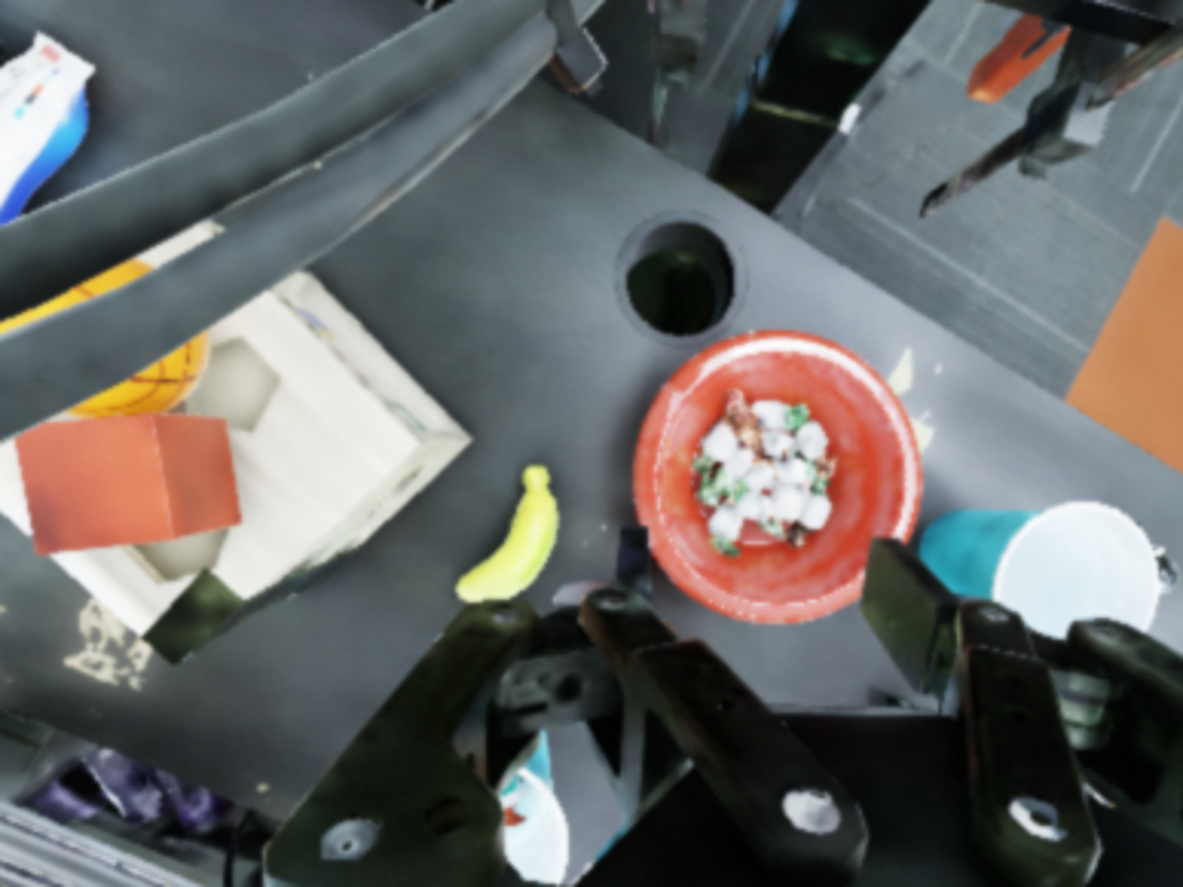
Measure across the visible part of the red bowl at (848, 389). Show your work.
Real size ~ 17.7 cm
Edges: (672, 579), (878, 373)
Size in pixels = sqrt((878 - 672)**2 + (579 - 373)**2) = 291 px
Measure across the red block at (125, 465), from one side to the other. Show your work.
Real size ~ 4.6 cm
Edges: (120, 416), (135, 544)
Size in pixels = sqrt((135 - 120)**2 + (544 - 416)**2) = 129 px
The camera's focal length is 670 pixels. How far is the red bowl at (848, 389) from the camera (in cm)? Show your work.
Distance = focal length * real size / size in pixels = 670 * 17.7 / 291 = 40.8 cm
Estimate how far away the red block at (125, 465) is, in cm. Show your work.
Distance = focal length * real size / size in pixels = 670 * 4.6 / 129 = 23.9 cm
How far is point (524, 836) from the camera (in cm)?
39.4
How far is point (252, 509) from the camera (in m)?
0.287
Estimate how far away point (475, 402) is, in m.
0.430
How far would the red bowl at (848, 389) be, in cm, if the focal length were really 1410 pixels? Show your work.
Distance = focal length * real size / size in pixels = 1410 * 17.7 / 291 = 85.8 cm
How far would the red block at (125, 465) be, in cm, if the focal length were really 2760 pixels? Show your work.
Distance = focal length * real size / size in pixels = 2760 * 4.6 / 129 = 98.4 cm
